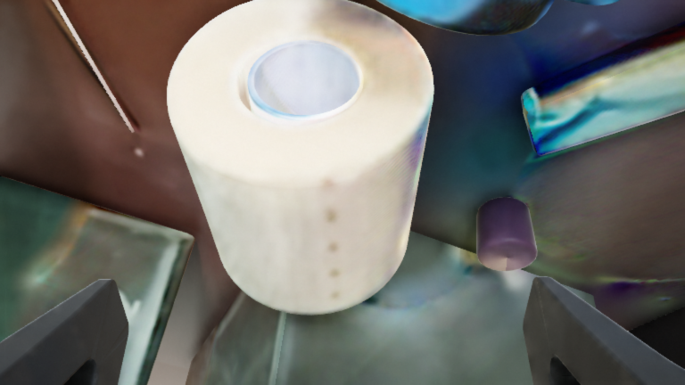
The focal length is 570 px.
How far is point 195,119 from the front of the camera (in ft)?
0.383

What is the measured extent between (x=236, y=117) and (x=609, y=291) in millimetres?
194

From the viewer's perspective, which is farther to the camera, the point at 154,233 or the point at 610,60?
the point at 154,233

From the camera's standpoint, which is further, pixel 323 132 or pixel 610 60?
pixel 610 60

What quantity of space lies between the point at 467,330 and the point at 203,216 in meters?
0.110

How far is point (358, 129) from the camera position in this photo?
115mm

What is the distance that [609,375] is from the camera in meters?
0.079

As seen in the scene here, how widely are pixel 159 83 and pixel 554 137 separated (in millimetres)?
116

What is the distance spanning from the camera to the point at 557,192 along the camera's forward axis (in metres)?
0.194

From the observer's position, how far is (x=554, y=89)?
14.9 cm

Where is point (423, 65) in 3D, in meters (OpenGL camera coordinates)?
(0.018, 0.028, -0.125)

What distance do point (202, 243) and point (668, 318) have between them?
205 mm

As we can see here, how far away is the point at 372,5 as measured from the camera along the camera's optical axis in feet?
0.470

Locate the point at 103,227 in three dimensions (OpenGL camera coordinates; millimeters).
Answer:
(-93, -14, -220)

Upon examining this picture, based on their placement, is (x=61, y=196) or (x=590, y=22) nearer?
(x=590, y=22)

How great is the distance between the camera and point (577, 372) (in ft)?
0.291

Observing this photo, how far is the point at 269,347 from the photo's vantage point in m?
0.182
